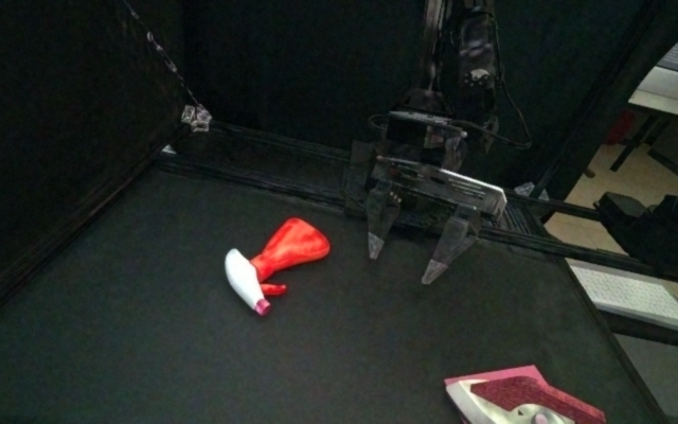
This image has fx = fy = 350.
pixel (271, 281) depth (from camera): 17.9 inches
measured distance pixel (271, 281) to pixel (650, 222): 27.6 inches
pixel (650, 222) range from camera: 25.7 inches
